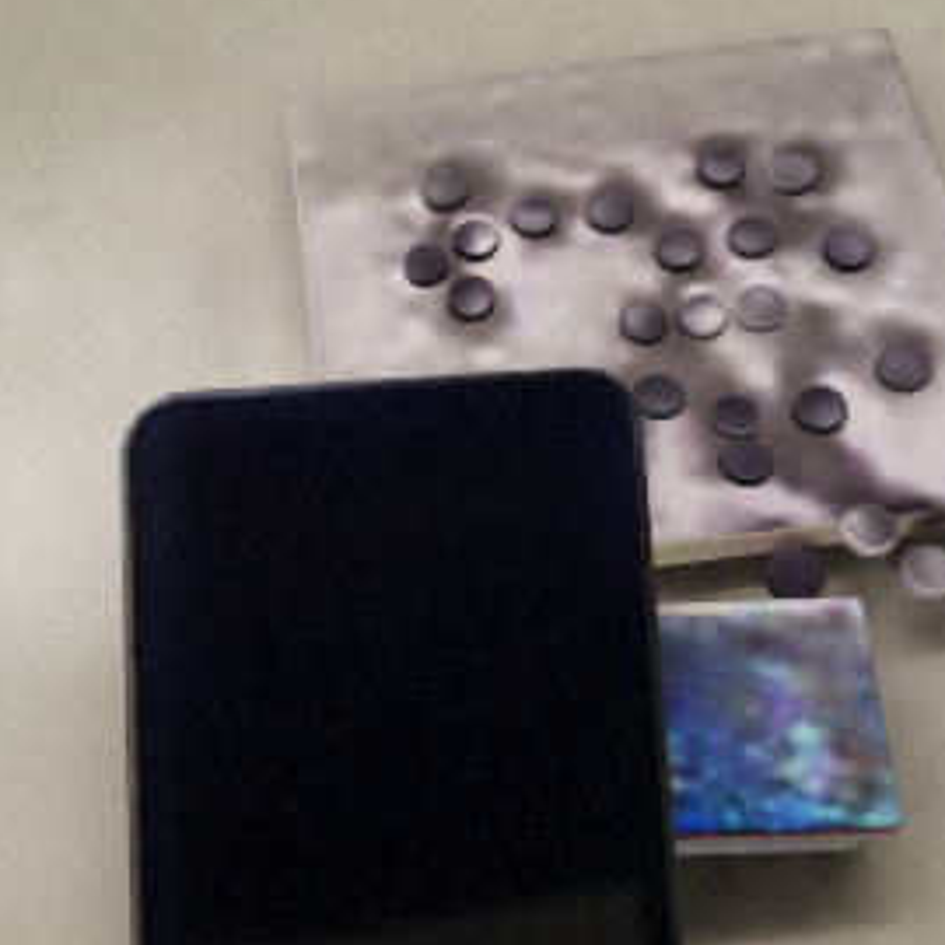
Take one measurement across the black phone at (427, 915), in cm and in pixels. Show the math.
Physical span ≈ 7.5 cm
Edges: (129, 923), (681, 910)
Apparent span = √((681 − 129)² + (923 − 910)²) = 552 px
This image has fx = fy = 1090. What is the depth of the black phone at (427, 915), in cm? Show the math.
Distance = focal length × physical span / apparent span = 1090 × 7.5 / 552 = 14.8 cm
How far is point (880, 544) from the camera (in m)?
0.181
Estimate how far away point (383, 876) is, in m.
0.149
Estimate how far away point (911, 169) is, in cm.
20.9
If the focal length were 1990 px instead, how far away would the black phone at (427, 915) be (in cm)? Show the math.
Distance = focal length × physical span / apparent span = 1990 × 7.5 / 552 = 27.0 cm
